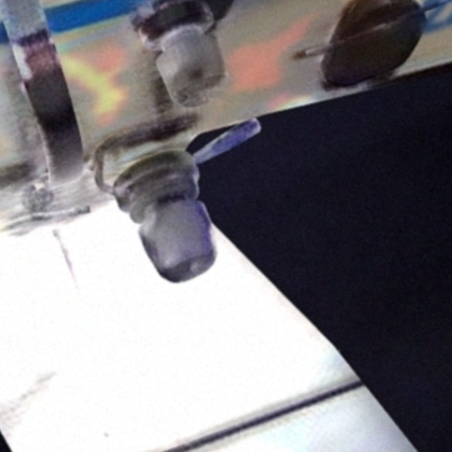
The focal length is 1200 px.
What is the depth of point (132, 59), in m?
0.30
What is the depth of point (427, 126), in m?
0.49
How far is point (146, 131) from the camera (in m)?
0.33
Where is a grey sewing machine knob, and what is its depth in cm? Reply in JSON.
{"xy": [151, 199], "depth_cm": 34.5}
